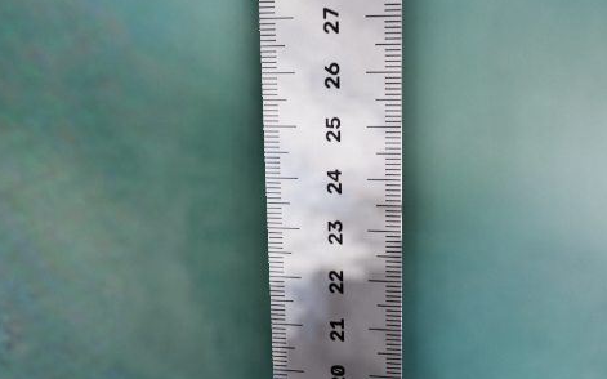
Q: I'd like the distance from the camera to the steel ruler seen at (317, 228). [centimeters] A rough figure will do.
A: 11 cm
Q: Please tell me the depth of the surface at (393, 192) as seen from the camera. [centimeters] A rough figure will do.
A: 11 cm
Q: Range to the surface at (358, 325)? [centimeters] A rough figure will do.
A: 12 cm
Q: Give me the depth of the surface at (327, 359). [centimeters] A rough figure will do.
A: 12 cm
Q: How far is the surface at (326, 156) from me, looking through this camera? [centimeters] A rough figure will do.
A: 11 cm
Q: How far does the steel ruler seen at (317, 228) sit from the surface at (358, 325)? [centimeters] A rough figure will do.
A: 2 cm
Q: The surface at (280, 210) is how far from the surface at (277, 62)? [centimeters] A rough figure will do.
A: 3 cm
